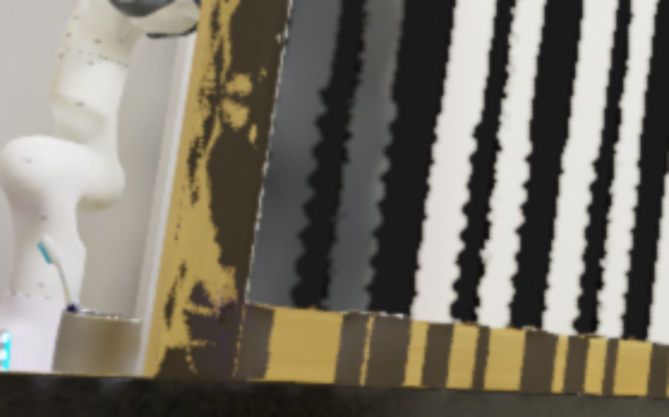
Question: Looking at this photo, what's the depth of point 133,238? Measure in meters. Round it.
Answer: 2.7

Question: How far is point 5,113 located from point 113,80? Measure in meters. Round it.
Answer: 1.1

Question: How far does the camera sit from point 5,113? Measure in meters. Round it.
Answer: 3.0

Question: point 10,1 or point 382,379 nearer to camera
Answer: point 382,379

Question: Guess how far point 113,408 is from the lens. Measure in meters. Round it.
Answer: 1.0

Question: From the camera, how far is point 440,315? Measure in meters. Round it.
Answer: 1.2

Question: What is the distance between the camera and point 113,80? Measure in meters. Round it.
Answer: 1.9

